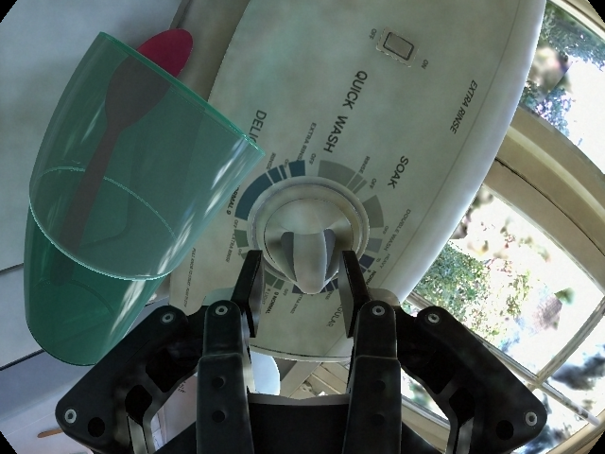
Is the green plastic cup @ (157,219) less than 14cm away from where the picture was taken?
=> Yes
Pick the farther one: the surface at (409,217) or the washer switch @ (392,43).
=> surface at (409,217)
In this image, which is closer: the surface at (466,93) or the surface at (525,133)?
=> surface at (466,93)
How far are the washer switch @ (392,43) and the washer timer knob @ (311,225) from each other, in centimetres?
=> 10.3
